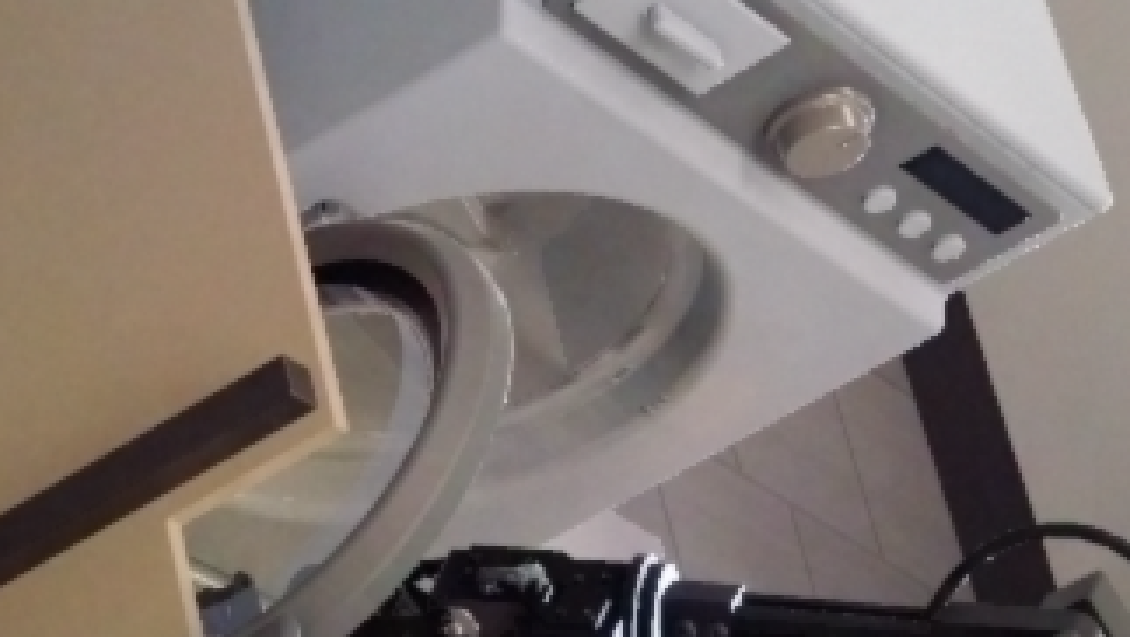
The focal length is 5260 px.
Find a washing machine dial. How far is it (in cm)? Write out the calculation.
Position in the image: (799, 124)
Endpoints: (768, 150), (873, 115)
Span in pixels = sqrt((873 - 768)^2 + (150 - 115)^2) = 111 px
Actual span: about 4.9 cm
Distance = focal length * actual span / span in pixels = 5260 * 4.9 / 111 = 232.2 cm
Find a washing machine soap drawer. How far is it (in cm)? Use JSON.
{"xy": [662, 19], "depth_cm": 220.4}
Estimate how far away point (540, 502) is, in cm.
251.6
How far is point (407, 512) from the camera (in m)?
2.080
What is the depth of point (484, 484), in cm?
250.2
